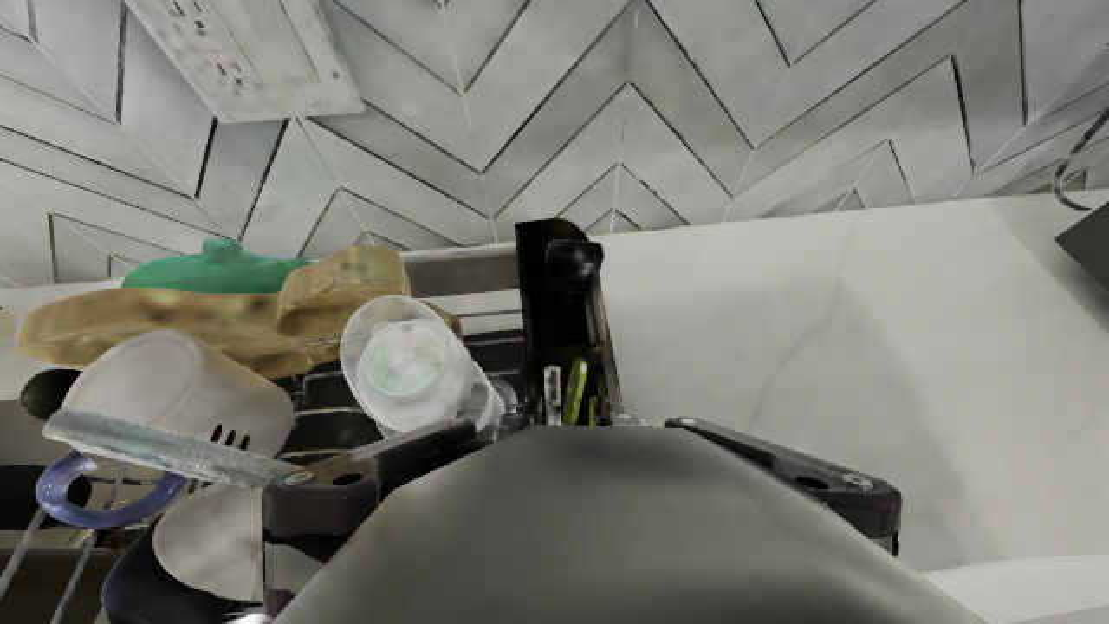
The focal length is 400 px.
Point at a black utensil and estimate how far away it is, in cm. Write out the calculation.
Pixel: (576, 264)
Edge pixels: (542, 275), (590, 282)
Size in pixels = sqrt((590 - 542)**2 + (282 - 275)**2) = 49 px
Actual size ~ 3.7 cm
Distance from the camera = focal length * actual size / size in pixels = 400 * 3.7 / 49 = 30.2 cm
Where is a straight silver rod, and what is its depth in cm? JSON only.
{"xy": [551, 371], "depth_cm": 17.9}
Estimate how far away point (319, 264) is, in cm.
22.1
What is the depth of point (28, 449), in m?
0.549
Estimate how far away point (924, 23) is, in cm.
33.6
